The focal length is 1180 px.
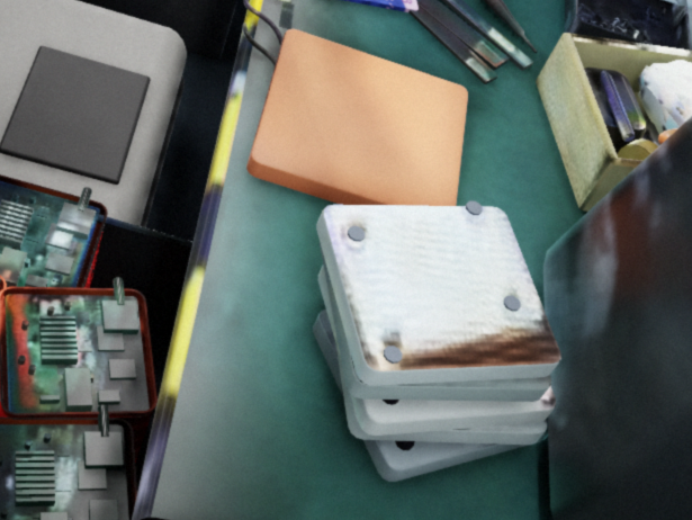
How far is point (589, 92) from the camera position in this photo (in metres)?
0.861

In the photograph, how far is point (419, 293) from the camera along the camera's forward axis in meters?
0.654

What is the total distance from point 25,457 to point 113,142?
635 mm

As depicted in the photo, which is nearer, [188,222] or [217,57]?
[188,222]

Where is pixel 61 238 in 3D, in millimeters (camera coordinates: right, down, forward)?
(-264, -20, 1098)

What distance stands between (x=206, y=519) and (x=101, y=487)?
0.347 m

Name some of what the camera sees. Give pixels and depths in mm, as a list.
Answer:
- circuit board (100, 366): 1013 mm
- white cover (401, 301): 646 mm

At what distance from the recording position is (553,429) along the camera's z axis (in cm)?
68.8

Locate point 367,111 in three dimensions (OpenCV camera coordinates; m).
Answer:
(0.015, -0.104, 0.836)

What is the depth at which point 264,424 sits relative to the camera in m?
0.669

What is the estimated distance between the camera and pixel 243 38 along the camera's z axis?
86.9 centimetres

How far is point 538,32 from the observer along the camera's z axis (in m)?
0.981

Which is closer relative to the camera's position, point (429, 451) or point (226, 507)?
point (226, 507)

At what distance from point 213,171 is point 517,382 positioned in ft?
0.825

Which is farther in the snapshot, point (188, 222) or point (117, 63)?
point (188, 222)

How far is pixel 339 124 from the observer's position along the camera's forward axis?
0.819 meters

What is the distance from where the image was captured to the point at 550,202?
85.7 cm

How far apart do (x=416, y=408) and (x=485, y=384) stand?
4.0 cm
